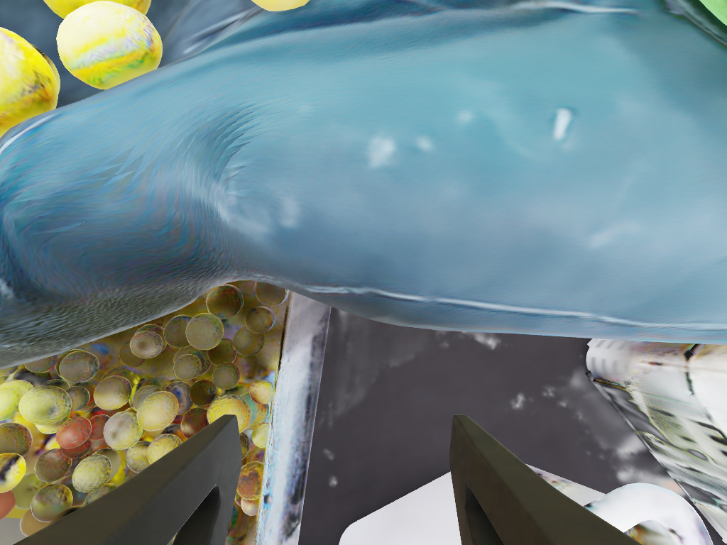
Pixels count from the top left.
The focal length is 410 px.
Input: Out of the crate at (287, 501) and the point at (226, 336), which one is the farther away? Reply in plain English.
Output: The farther one is the point at (226, 336).
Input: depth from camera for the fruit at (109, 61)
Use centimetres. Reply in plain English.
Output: Looks like 13.4 cm.
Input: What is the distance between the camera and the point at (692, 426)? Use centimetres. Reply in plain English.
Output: 37.3 cm or so.
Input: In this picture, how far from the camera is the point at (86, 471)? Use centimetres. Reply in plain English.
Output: Looks like 31.1 cm.
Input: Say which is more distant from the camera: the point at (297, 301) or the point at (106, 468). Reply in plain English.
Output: The point at (106, 468) is farther.
